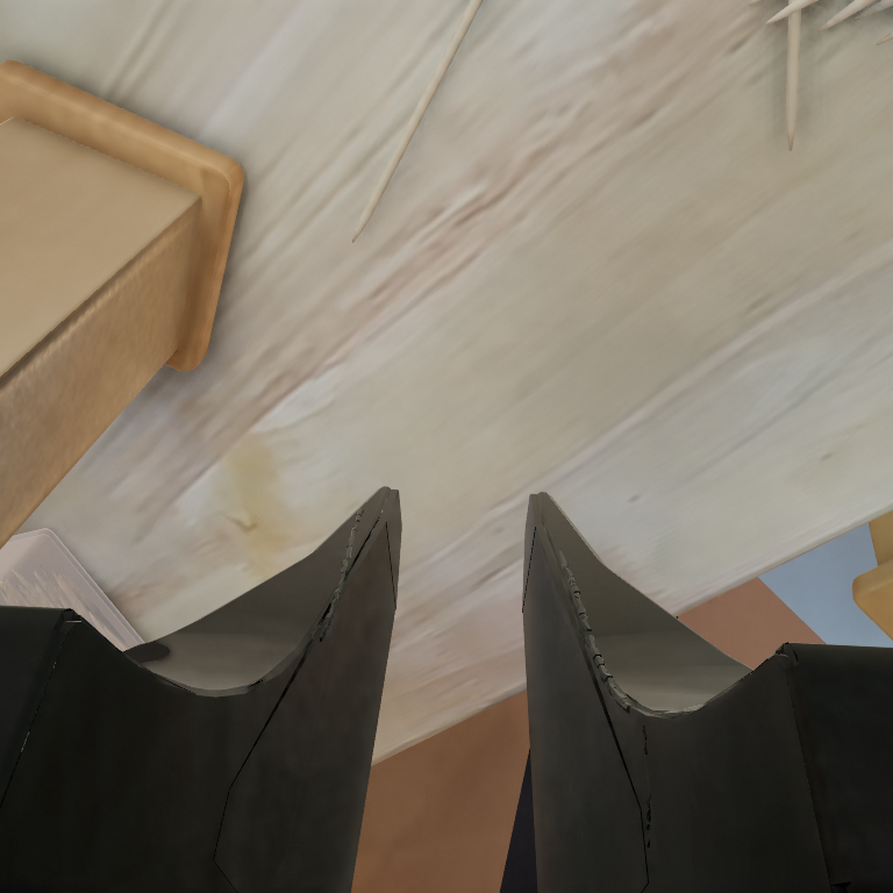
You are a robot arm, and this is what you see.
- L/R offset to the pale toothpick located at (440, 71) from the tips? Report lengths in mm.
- left: 8 mm
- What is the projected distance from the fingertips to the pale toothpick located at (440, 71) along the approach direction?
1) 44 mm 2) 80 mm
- 2
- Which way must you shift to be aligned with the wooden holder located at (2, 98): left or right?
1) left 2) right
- 1
